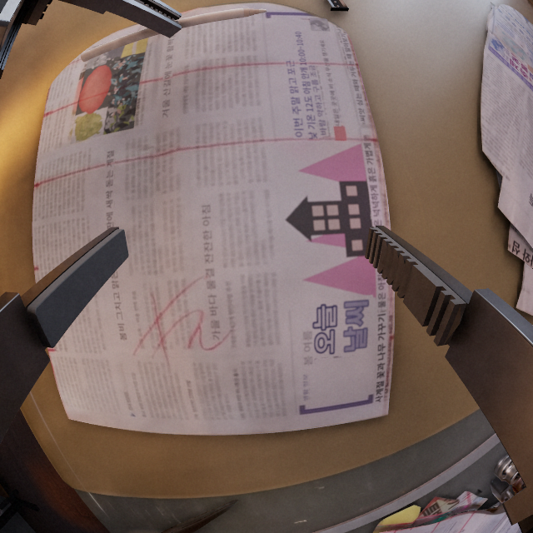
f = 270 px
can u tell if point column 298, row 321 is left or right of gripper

right

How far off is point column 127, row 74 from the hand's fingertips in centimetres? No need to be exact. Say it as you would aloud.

twenty-two centimetres

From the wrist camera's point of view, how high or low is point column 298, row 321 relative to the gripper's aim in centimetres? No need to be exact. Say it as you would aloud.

eight centimetres down

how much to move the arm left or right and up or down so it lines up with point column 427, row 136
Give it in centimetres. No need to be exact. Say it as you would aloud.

sixteen centimetres to the right; five centimetres up

